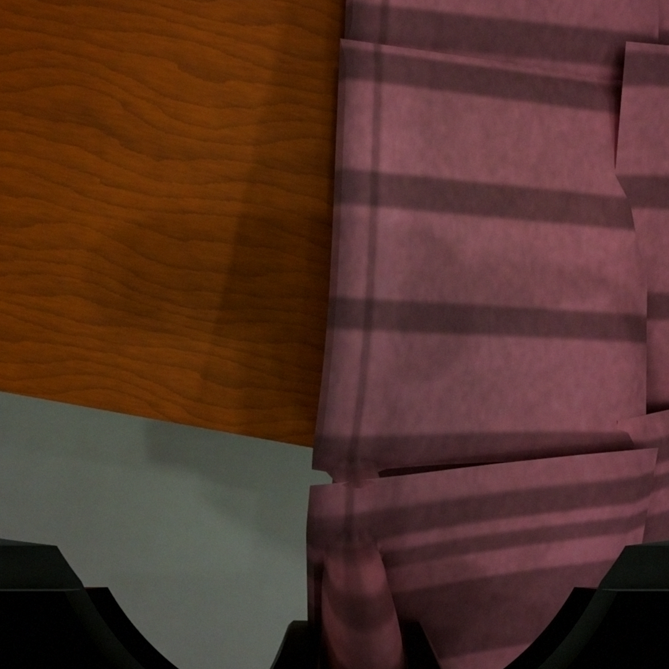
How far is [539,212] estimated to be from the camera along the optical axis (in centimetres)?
12.7

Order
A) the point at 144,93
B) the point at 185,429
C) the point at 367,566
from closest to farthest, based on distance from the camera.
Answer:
the point at 367,566
the point at 144,93
the point at 185,429

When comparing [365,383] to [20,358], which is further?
[20,358]

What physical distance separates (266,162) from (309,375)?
5.9 centimetres

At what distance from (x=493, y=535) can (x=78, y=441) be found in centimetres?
22.3

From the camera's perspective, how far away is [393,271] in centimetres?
12.0

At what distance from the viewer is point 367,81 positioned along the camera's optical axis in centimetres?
12.1

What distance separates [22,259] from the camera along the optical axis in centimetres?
16.3

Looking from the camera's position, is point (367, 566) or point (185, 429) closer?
point (367, 566)

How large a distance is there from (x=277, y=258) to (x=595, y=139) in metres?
0.083

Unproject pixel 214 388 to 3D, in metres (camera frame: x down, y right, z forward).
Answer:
(0.015, -0.034, 0.169)

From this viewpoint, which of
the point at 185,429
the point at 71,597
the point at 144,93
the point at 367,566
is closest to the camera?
the point at 71,597

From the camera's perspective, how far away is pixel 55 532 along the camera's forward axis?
293 mm

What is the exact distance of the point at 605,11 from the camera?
5.09 inches

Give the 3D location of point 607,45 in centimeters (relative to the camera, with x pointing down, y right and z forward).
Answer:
(-6.5, 6.1, 13.1)

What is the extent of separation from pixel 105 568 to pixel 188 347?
18.7 cm

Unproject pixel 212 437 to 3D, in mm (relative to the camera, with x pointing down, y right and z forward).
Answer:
(49, -57, 279)

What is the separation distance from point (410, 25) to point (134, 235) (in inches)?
3.46

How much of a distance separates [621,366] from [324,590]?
79mm

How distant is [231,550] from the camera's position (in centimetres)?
29.2

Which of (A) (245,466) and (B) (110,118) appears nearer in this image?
(B) (110,118)

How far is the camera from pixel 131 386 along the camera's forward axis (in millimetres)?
170

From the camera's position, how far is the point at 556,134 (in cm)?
12.8
